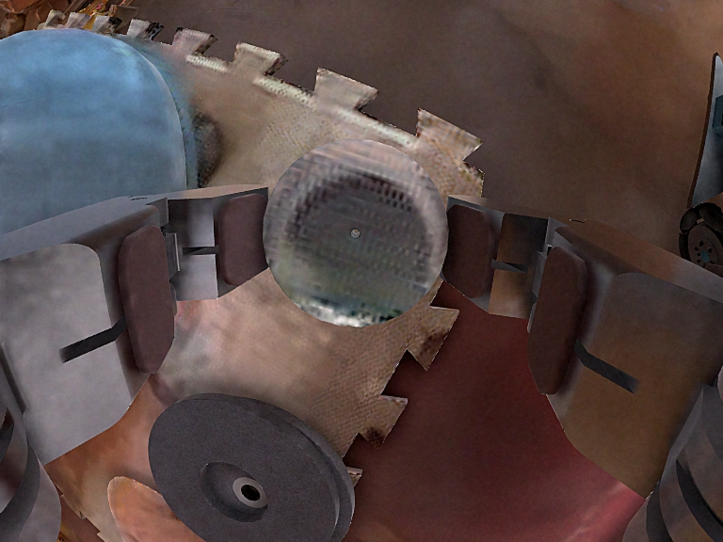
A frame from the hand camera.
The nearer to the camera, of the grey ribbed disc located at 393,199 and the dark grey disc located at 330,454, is the grey ribbed disc.
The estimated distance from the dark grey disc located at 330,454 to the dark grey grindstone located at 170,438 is 5 inches.
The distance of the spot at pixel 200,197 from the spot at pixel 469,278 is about 4 inches.
